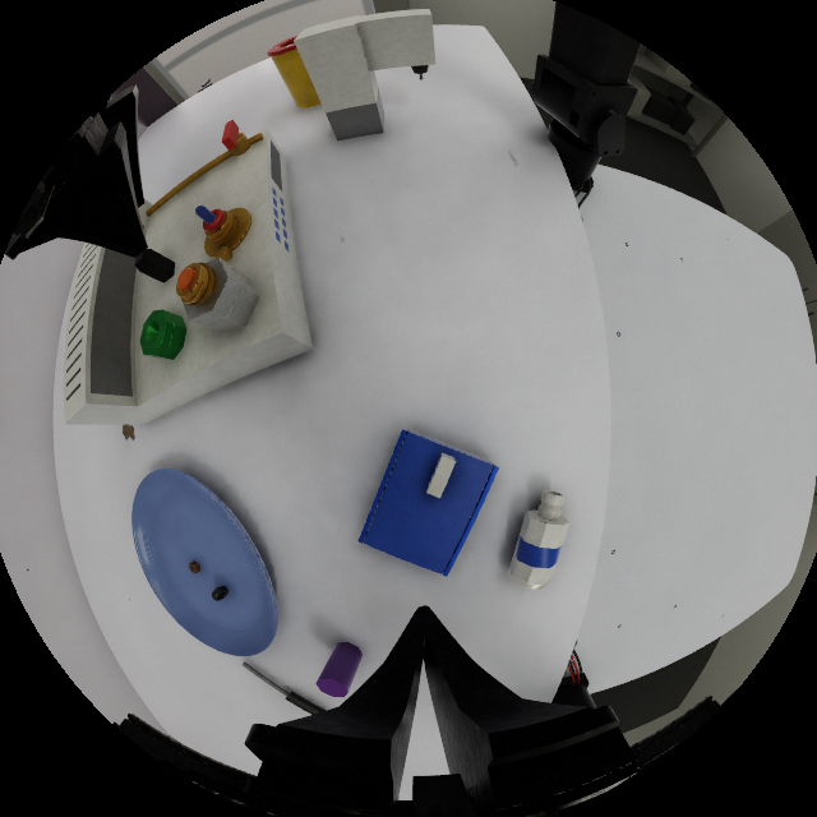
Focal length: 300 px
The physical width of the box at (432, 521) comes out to 60 mm.
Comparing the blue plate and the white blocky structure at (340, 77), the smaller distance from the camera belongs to the white blocky structure.
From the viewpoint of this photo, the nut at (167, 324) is 146 mm away.
